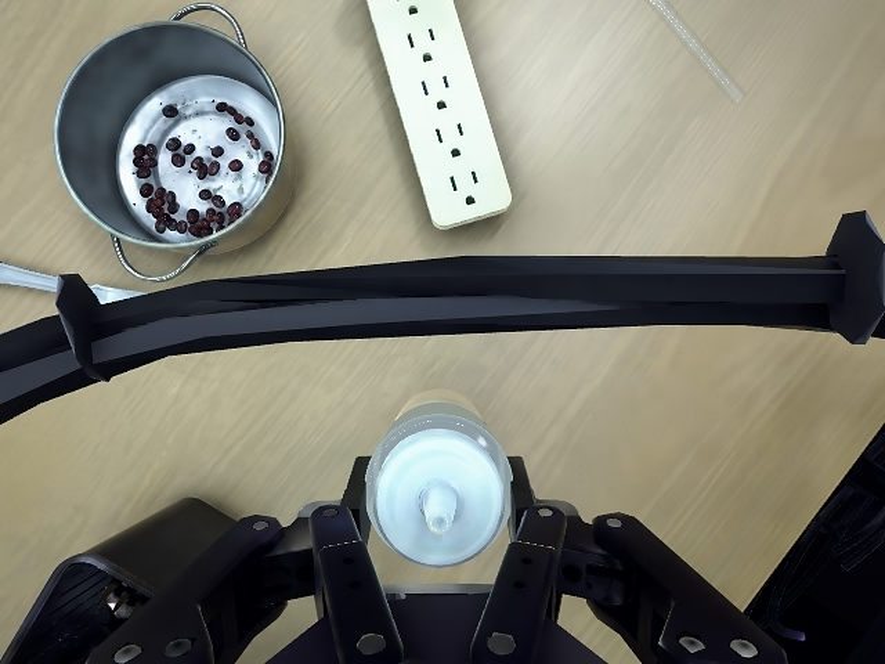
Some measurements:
> Along the hand's up/down axis, how far is the clear straw at (x=664, y=7) from the gripper's pointing line?
8.3 inches up.
> How far past the fingertips, in the pointing direction, is the silver metal pot at (x=203, y=71)?
7.3 inches.
> Is the white power strip at (x=457, y=179) less than 9.9 inches away from the gripper tips or not?
Yes.
> In the wrist camera image, what side-to-side and up-down translation aligns the tool tip with the silver metal pot at (x=203, y=71)?
5.6 inches to the left, then 6.8 inches up.
> please estimate depth for the clear straw at (x=664, y=7)
14.3 inches.
> teleop check: sideways distance from claw to the clear straw at (x=664, y=7)?
5.4 inches to the right.
